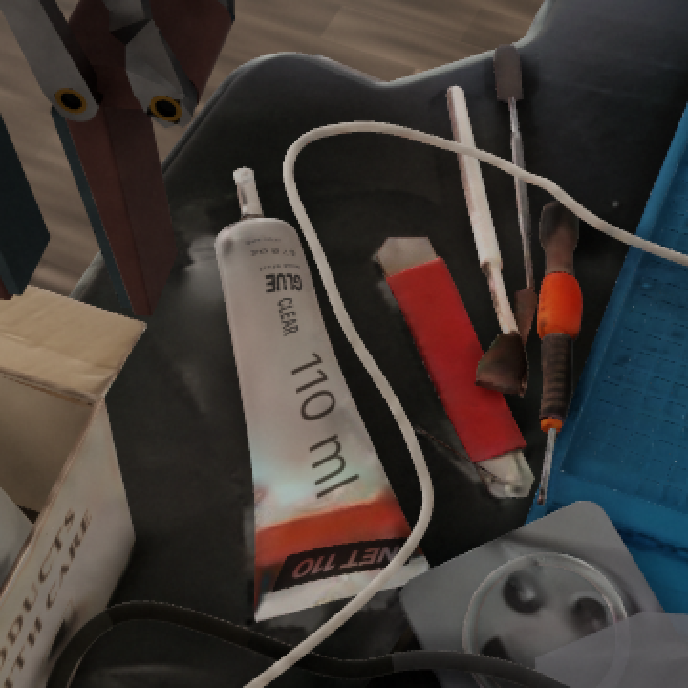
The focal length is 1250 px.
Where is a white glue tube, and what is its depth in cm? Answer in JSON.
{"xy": [297, 476], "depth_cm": 44.8}
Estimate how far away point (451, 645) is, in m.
0.41
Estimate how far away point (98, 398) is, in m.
0.37
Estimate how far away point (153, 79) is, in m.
0.22
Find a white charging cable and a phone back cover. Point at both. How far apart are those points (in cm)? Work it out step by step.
White charging cable: pixel (293, 660), depth ≈ 39.7 cm
Phone back cover: pixel (478, 597), depth ≈ 41.6 cm
Gap across the image ≈ 6.3 cm
Depth gap = 41.6 - 39.7 = 1.9 cm
Distance = √(gap across the image² + depth gap²) = √(6.3² + 1.9²) = 6.6 cm
